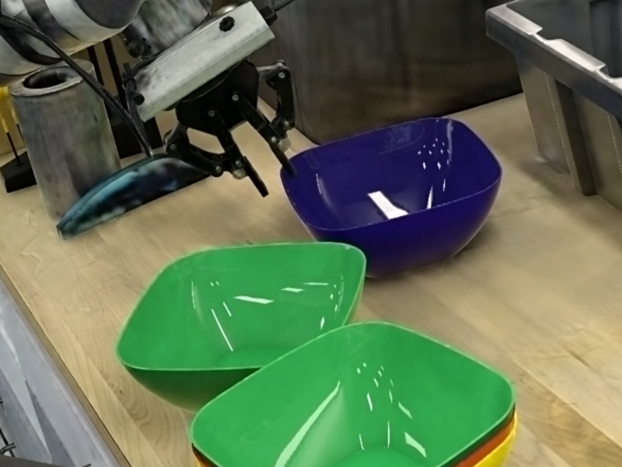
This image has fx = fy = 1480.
Check whether the distance from the camera to the dark blue bowl @ (442, 187) exceeds 1 meter. Yes.
Depth-wise, which is further back, the green bowl @ (356, 450) or the surface at (291, 186)? Use a full sentence. Between the green bowl @ (356, 450) and the surface at (291, 186), the greater distance from the camera belongs to the surface at (291, 186).
Estimate the distance between the camera and the surface at (390, 403). A rough figure will do. Use a full sentence. The z-distance from the camera to the surface at (390, 403) is 1.1 meters.
Need to know the nearer one: the surface at (183, 336) or the surface at (386, 8). Use a full sentence. Between the surface at (183, 336) and the surface at (386, 8), the one more in the foreground is the surface at (183, 336).
In terms of distance from the camera, by what margin does the surface at (404, 164) exceed the surface at (327, 451)? A rough figure will do. Use a full sentence. The surface at (404, 164) is more remote from the camera than the surface at (327, 451) by 0.4 meters.
